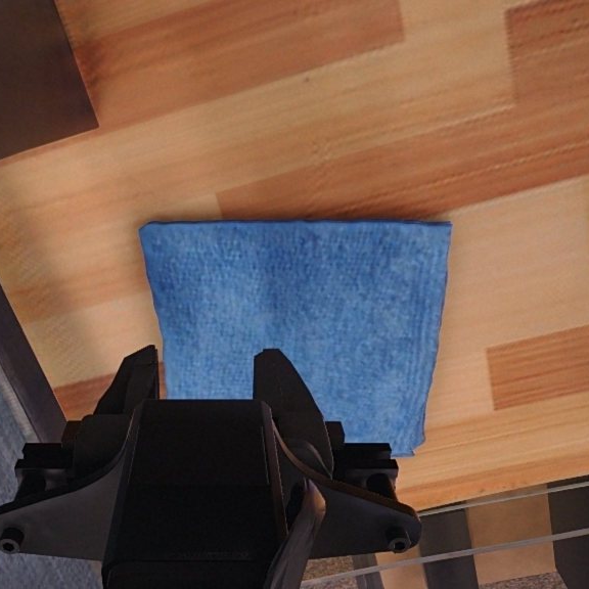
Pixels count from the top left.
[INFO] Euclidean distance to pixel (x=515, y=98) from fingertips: 137 mm
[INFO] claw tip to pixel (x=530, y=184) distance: 130 mm
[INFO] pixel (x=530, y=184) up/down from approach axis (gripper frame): up: 57 mm
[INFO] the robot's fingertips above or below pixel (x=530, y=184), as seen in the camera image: below
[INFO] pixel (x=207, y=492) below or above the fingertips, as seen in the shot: below
